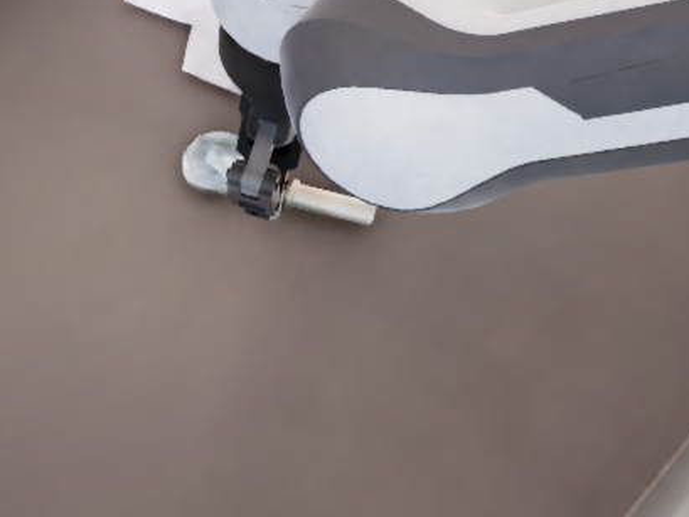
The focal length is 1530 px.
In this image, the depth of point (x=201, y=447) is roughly 81 cm.
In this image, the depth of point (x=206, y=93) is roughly 94 cm.
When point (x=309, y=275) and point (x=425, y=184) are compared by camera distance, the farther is point (x=309, y=275).
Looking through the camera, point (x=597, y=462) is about 83 cm away.
